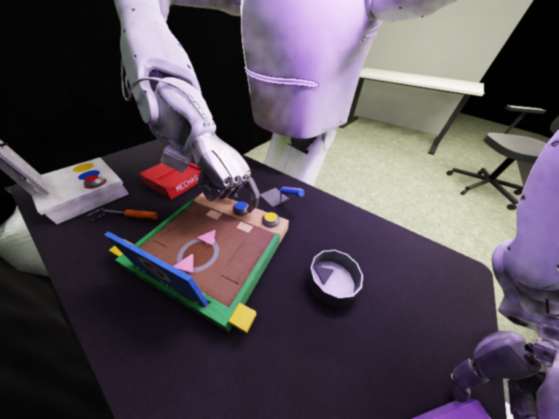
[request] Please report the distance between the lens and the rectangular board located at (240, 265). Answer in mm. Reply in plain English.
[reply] From the viewpoint of this photo, the rectangular board located at (240, 265) is 367 millimetres away.
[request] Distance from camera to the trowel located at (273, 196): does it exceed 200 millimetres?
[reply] yes
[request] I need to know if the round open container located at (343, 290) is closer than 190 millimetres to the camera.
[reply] no
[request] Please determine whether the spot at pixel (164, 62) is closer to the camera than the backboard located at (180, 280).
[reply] no
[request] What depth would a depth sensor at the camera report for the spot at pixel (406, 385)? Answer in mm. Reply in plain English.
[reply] The estimated depth of the spot at pixel (406, 385) from the camera is 275 millimetres.
